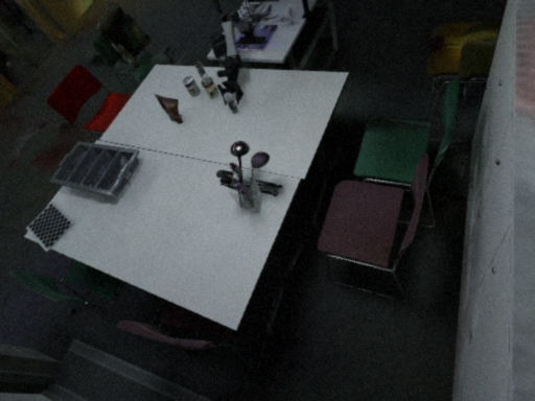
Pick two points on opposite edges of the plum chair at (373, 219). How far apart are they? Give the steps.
True size ≈ 47.7 cm
Edges: (327, 211), (418, 228)
Size in the image = √((418 − 327)² + (228 − 211)²) = 93 px
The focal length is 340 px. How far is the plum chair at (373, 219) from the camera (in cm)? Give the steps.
Distance = focal length × true size / size in the image = 340 × 47.7 / 93 = 174.4 cm
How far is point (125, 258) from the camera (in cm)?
169.9
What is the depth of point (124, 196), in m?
1.927
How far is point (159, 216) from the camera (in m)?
1.777
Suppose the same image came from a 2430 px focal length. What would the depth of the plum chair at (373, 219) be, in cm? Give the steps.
Distance = focal length × true size / size in the image = 2430 × 47.7 / 93 = 1246.4 cm
